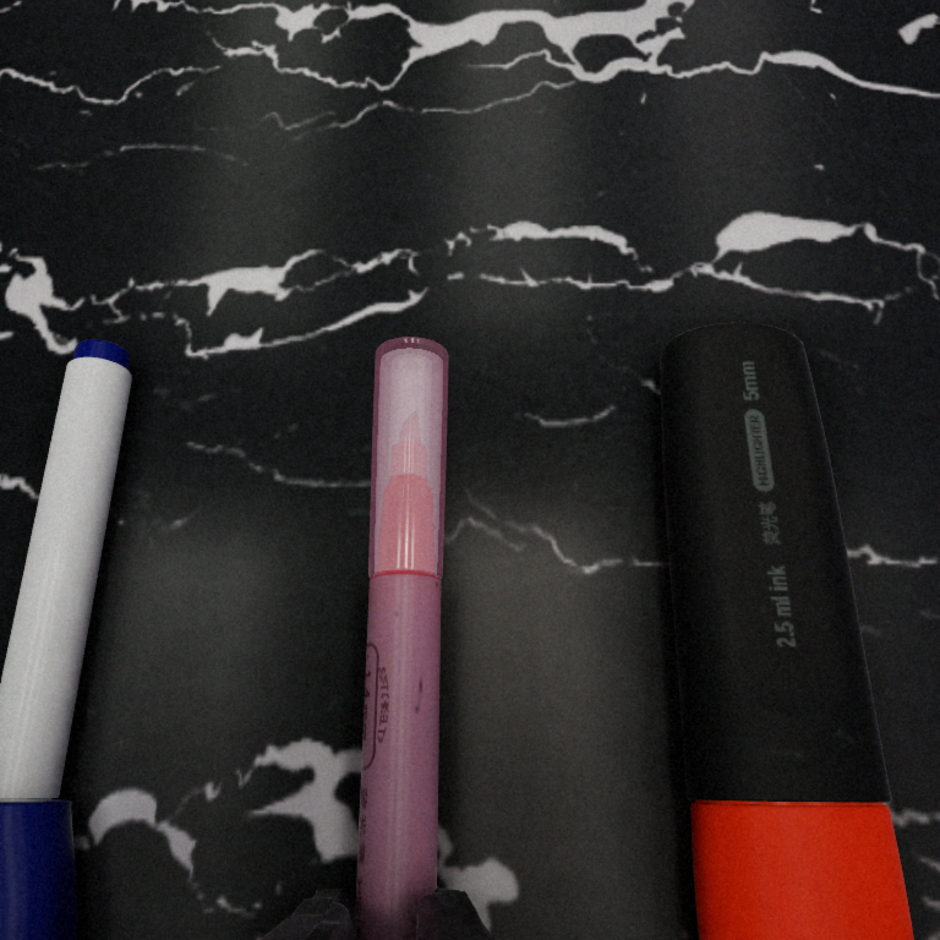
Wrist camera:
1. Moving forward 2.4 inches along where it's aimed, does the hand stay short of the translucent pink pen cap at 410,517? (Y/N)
N
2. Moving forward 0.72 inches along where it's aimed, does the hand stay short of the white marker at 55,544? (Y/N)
Y
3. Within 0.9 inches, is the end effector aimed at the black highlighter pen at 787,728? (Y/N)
N
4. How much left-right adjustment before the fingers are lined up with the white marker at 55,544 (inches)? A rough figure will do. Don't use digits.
Left by two inches
